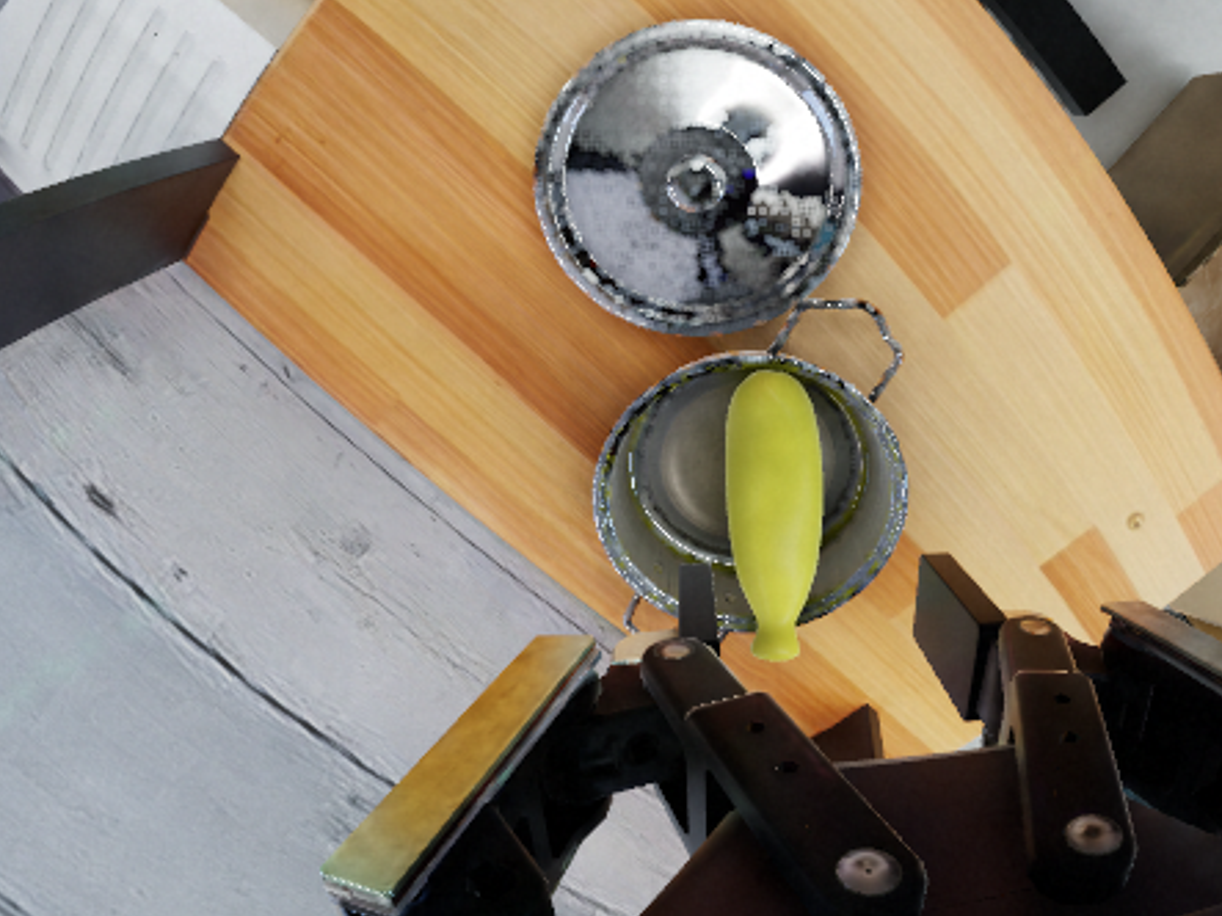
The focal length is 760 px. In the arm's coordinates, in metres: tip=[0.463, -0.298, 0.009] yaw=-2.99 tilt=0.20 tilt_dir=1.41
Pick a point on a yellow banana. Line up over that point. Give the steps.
Yellow banana: pixel (782, 456)
Going straight down, the gripper lands at: (789, 460)
Error right in the image ≈ -0.003 m
Error up in the image ≈ 0.001 m
Image right, in the arm's axes = (cos(yaw), sin(yaw)) = (cos(-2.99), sin(-2.99)) = (-0.989, -0.151)
Image up, in the arm's axes = (-sin(yaw), cos(yaw)) = (0.151, -0.989)
Move = error right × image right + error up × image up = -0.003 × (-0.989, -0.151) + 0.001 × (0.151, -0.989) = (0.003, -0.001) m
Target = tip + move = (0.463, -0.298) + (0.003, -0.001) = (0.466, -0.299) m
Length of the move = √(0.003² + (-0.001)²) = 0.003 m
Lined up before moving (within 0.02 m)? 0.003 < 0.02, so yes
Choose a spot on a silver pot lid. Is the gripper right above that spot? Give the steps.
Silver pot lid: pixel (649, 219)
Going straight down, the gripper lands at: (789, 460)
Error right in the image ≈ -0.041 m
Error up in the image ≈ 0.069 m
Image right, in the arm's axes = (cos(yaw), sin(yaw)) = (cos(-2.99), sin(-2.99)) = (-0.989, -0.151)
Image up, in the arm's axes = (-sin(yaw), cos(yaw)) = (0.151, -0.989)
Move = error right × image right + error up × image up = -0.041 × (-0.989, -0.151) + 0.069 × (0.151, -0.989) = (0.051, -0.062) m
Target = tip + move = (0.463, -0.298) + (0.051, -0.062) = (0.514, -0.360) m
Length of the move = √(0.051² + (-0.062)²) = 0.080 m
Lined up (within 0.02 m)? 0.080 ≥ 0.02, so no
